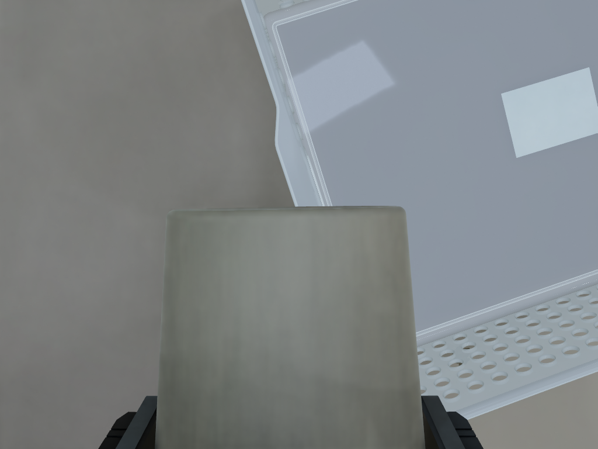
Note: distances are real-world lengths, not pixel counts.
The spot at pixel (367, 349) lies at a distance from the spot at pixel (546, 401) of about 26 cm.
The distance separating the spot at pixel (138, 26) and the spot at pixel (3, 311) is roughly 16 cm.
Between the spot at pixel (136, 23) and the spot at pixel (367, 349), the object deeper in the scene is the spot at pixel (136, 23).
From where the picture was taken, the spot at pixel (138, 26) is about 33 cm away.
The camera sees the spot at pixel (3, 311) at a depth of 34 cm.
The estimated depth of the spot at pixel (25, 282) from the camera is 34 cm.
